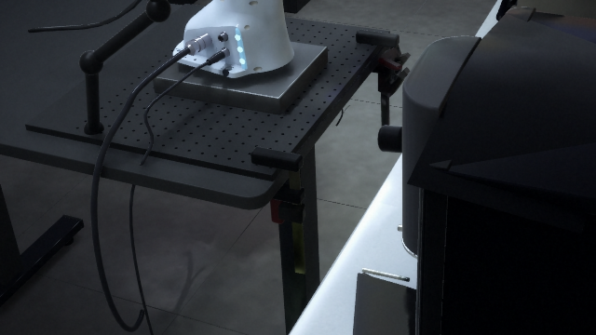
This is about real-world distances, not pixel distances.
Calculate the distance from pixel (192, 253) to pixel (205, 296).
0.19 m.
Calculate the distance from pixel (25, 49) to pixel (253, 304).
0.84 m.
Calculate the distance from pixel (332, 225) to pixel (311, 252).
0.70 m.
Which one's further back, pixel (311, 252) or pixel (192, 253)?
Pixel (192, 253).
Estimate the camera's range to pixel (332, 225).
2.50 m.
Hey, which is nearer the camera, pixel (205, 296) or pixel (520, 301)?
Pixel (520, 301).
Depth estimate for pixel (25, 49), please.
1.87 m.
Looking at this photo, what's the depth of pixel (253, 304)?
2.24 m.
